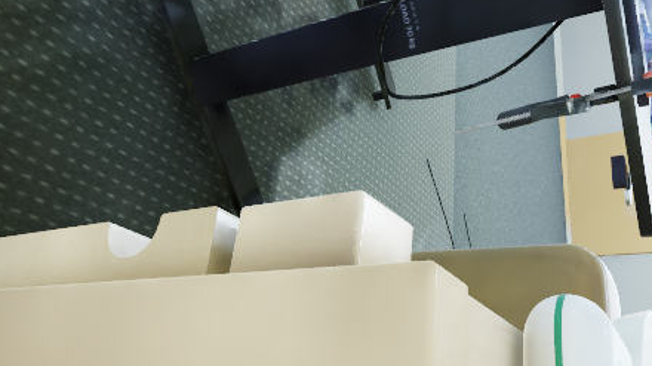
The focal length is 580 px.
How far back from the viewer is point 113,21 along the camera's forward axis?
3.145ft

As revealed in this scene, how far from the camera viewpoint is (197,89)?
0.994 m

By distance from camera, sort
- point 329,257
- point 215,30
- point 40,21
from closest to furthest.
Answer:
point 329,257, point 40,21, point 215,30

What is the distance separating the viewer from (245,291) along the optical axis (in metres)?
0.127

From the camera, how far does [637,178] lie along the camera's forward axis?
0.669 meters

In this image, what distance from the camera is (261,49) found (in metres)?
0.907

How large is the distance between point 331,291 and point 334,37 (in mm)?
766

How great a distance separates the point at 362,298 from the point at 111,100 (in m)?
0.909

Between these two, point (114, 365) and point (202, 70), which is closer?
point (114, 365)

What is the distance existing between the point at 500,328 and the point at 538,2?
2.148 ft

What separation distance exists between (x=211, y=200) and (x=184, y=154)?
0.335 feet

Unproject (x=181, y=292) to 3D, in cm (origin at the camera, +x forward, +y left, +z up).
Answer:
(13.7, 3.4, -2.6)

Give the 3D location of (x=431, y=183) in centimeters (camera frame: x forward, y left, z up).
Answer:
(205.3, -37.4, 0.0)

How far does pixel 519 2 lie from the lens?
0.714 metres

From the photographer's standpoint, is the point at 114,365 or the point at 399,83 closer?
the point at 114,365

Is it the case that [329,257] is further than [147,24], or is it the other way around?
[147,24]

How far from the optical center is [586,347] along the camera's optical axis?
140mm

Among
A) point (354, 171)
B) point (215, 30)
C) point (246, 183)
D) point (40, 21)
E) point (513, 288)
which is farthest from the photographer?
point (354, 171)

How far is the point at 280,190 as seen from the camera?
1.287 meters

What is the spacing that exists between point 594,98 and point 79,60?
0.725 meters

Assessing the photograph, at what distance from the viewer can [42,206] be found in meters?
0.813

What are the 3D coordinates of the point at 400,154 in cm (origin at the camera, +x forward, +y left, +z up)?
(185.8, -23.9, 9.0)

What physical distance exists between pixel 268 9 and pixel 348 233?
1.287 metres
